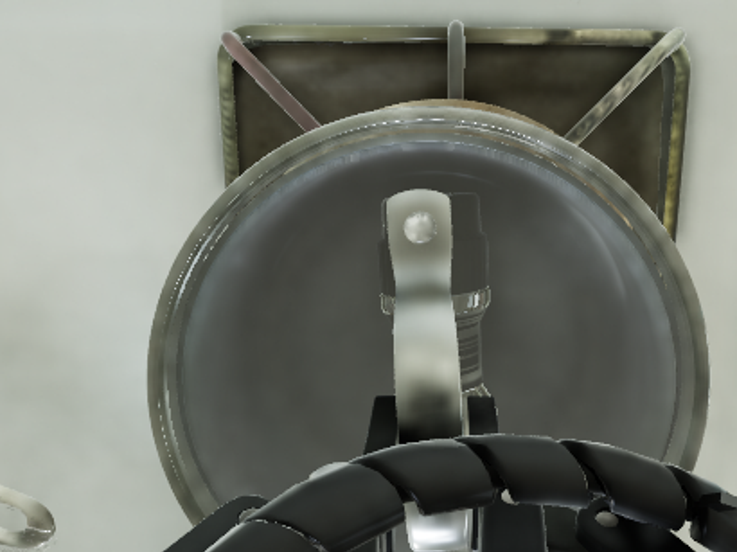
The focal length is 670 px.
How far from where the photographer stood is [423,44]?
0.326 m

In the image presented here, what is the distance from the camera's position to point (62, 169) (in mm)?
355

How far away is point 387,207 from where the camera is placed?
0.184 m

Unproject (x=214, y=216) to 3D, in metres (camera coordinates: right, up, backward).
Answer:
(-0.042, 0.016, -0.195)

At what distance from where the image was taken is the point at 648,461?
10.8 centimetres

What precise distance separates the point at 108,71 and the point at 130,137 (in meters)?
0.031

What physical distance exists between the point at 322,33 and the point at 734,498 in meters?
0.278

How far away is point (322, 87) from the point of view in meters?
0.342

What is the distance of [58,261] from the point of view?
362 mm

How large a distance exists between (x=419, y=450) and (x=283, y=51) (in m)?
0.274

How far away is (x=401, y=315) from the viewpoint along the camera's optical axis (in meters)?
0.166

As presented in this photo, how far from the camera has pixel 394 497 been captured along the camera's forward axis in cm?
9.0

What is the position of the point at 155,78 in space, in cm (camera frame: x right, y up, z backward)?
(-10.0, 9.3, -34.4)

